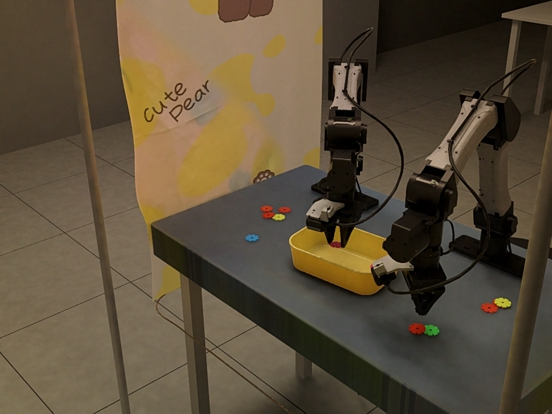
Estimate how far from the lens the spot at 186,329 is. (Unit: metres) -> 1.93
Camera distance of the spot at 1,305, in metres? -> 2.79
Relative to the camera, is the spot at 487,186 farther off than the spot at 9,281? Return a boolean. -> false
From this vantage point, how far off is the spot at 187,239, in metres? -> 1.72
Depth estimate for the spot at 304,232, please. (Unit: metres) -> 1.63
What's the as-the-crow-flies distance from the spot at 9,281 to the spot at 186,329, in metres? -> 1.35
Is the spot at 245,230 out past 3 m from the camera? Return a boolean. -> false
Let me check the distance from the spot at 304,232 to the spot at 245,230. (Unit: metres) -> 0.20
